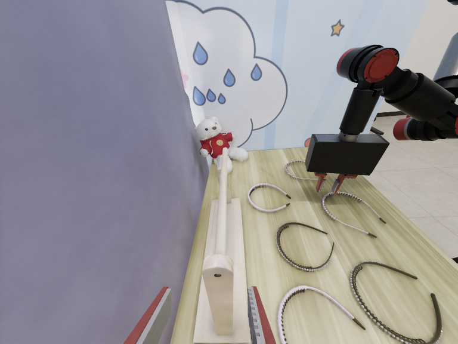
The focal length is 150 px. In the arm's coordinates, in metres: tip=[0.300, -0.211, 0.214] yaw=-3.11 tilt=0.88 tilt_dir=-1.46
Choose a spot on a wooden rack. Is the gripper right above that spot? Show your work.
Wooden rack: pixel (220, 313)
Where the gripper would land: below the image
Gap right in the image ≈ -0.009 m
Gap up in the image ≈ 0.016 m
Image right, in the arm's axes = (cos(yaw), sin(yaw)) = (cos(-3.11), sin(-3.11)) = (-1.000, -0.032)
Image up, in the arm's axes = (-sin(yaw), cos(yaw)) = (0.032, -1.000)
Move = gap right × image right + gap up × image up = -0.009 × (-1.000, -0.032) + 0.016 × (0.032, -1.000) = (0.010, -0.016) m
Target = tip + move = (0.300, -0.211) + (0.010, -0.016) = (0.310, -0.227) m
Distance to move = √(0.010² + (-0.016)²) = 0.019 m
Lined up (within 0.02 m)? 0.019 < 0.02, so yes
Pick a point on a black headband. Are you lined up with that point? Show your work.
Black headband: pixel (439, 324)
Where the gripper would land: below the image
Gap right in the image ≈ 0.350 m
Gap up in the image ≈ 0.019 m
Image right, in the arm's axes = (cos(yaw), sin(yaw)) = (cos(-3.11), sin(-3.11)) = (-1.000, -0.032)
Image up, in the arm's axes = (-sin(yaw), cos(yaw)) = (0.032, -1.000)
Move = gap right × image right + gap up × image up = 0.350 × (-1.000, -0.032) + 0.019 × (0.032, -1.000) = (-0.349, -0.030) m
Target = tip + move = (0.300, -0.211) + (-0.349, -0.030) = (-0.049, -0.241) m
Distance to move = √((-0.349)² + (-0.030)²) = 0.350 m
Lined up (within 0.02 m)? 0.350 ≥ 0.02, so no
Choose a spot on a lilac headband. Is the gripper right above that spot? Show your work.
Lilac headband: pixel (278, 209)
Where the gripper would land: below the image
Gap right in the image ≈ 0.146 m
Gap up in the image ≈ 0.281 m
Image right, in the arm's axes = (cos(yaw), sin(yaw)) = (cos(-3.11), sin(-3.11)) = (-1.000, -0.032)
Image up, in the arm's axes = (-sin(yaw), cos(yaw)) = (0.032, -1.000)
Move = gap right × image right + gap up × image up = 0.146 × (-1.000, -0.032) + 0.281 × (0.032, -1.000) = (-0.137, -0.286) m
Target = tip + move = (0.300, -0.211) + (-0.137, -0.286) = (0.163, -0.497) m
Distance to move = √((-0.137)² + (-0.286)²) = 0.317 m
Lined up (within 0.02 m)? 0.317 ≥ 0.02, so no
